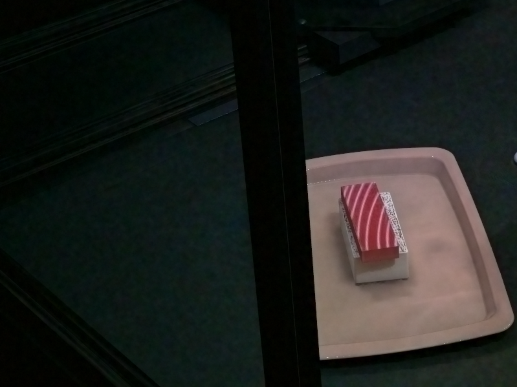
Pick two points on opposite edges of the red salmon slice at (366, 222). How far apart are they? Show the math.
Actual size ≈ 2.6 cm
Endpoints: (350, 228), (388, 216)
Size in the image = sqrt((388 - 350)^2 + (228 - 216)^2) = 40 px
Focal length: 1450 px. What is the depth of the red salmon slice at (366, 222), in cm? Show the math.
Depth = focal length * actual size / size in the image = 1450 * 2.6 / 40 = 94.2 cm
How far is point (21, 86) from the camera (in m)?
1.20
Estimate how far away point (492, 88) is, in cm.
118.1
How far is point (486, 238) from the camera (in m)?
0.98
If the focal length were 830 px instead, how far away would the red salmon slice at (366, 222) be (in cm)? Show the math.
Depth = focal length * actual size / size in the image = 830 * 2.6 / 40 = 54.0 cm
